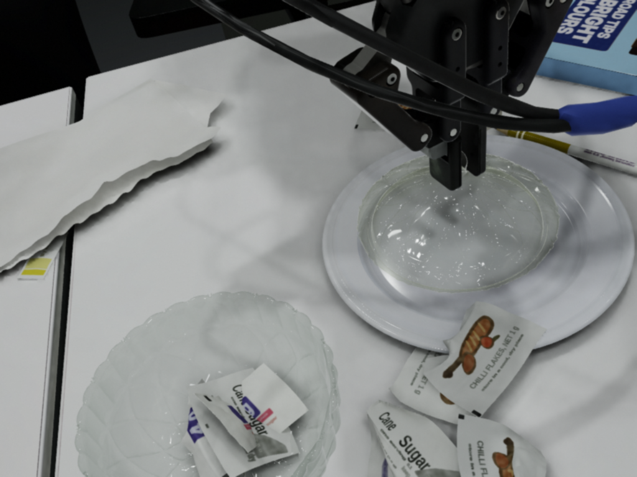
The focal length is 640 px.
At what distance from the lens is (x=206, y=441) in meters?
0.321

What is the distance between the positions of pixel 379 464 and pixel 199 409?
0.095m

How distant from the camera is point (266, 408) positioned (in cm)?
33.4

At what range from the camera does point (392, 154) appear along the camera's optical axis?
0.465 metres

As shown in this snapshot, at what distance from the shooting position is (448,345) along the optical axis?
341 millimetres

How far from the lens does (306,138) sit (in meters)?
0.518

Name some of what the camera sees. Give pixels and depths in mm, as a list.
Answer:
- white paper (50, 197): 503 mm
- clear round dishware (440, 243): 368 mm
- white seasoning packet (474, 350): 337 mm
- bent sugar packet (259, 399): 337 mm

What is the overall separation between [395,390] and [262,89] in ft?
1.103

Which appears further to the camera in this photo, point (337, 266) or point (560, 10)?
point (337, 266)

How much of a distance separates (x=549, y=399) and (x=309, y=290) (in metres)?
0.154

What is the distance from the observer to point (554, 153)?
438 millimetres

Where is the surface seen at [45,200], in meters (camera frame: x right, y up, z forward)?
(-0.214, 0.029, 0.501)

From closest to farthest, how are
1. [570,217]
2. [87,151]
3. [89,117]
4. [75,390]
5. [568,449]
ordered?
[568,449] < [75,390] < [570,217] < [87,151] < [89,117]

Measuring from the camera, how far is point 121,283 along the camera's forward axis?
43.8 centimetres

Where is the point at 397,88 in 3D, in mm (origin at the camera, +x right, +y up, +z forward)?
(36, 69, 293)

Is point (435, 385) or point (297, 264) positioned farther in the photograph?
point (297, 264)

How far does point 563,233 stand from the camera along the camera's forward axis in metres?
0.401

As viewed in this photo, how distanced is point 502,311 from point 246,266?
0.554 feet
